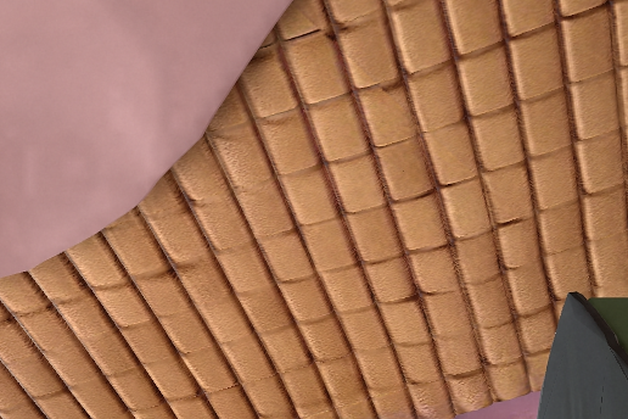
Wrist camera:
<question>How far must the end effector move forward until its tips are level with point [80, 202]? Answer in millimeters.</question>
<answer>about 363 mm</answer>
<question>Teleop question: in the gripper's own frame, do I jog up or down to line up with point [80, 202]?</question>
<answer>down</answer>
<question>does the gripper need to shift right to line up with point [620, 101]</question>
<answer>yep</answer>
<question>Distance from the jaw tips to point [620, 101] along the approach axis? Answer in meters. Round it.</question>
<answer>about 0.38 m</answer>
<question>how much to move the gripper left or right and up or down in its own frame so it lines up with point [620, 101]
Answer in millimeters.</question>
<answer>202 mm right, 86 mm down</answer>
